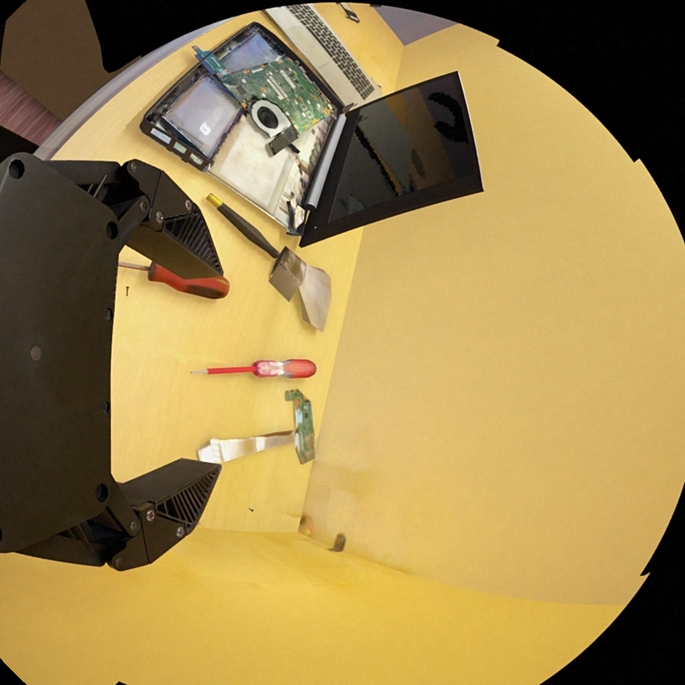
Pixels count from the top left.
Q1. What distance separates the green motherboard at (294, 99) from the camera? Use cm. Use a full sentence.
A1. From where the picture was taken, the green motherboard at (294, 99) is about 40.0 cm away.

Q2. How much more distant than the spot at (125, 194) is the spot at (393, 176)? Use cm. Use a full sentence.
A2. The additional distance from the camera to the spot at (393, 176), beyond the spot at (125, 194), is 25.6 cm.

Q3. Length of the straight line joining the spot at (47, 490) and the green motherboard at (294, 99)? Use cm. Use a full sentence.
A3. The spot at (47, 490) and the green motherboard at (294, 99) sit about 54.7 cm from each other.

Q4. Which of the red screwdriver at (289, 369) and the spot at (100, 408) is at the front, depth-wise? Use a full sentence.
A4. In the comparison between the red screwdriver at (289, 369) and the spot at (100, 408), the closer to the camera is the spot at (100, 408).

